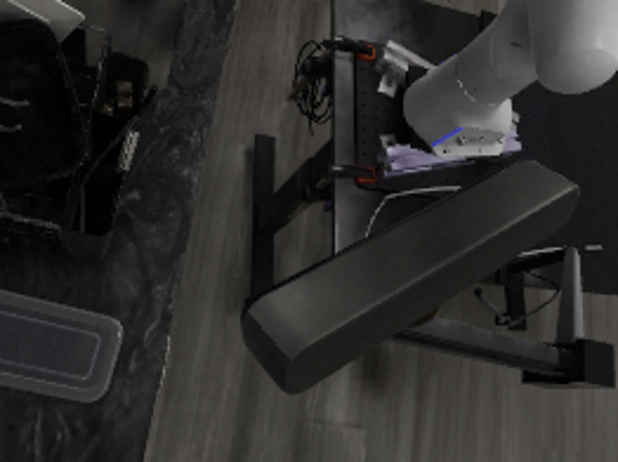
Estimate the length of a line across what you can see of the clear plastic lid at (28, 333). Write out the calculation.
Actual size ≈ 12.5 cm
Edges: (16, 388), (37, 299)
Size in the image = sqrt((37 - 16)^2 + (388 - 299)^2) = 91 px
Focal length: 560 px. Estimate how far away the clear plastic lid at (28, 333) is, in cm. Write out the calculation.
Depth = focal length * actual size / size in the image = 560 * 12.5 / 91 = 76.9 cm
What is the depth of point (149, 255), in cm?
87.0
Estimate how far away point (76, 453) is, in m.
0.779
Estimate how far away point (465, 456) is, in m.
1.958
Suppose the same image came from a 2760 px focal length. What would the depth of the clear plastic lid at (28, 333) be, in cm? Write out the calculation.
Depth = focal length * actual size / size in the image = 2760 * 12.5 / 91 = 379.1 cm
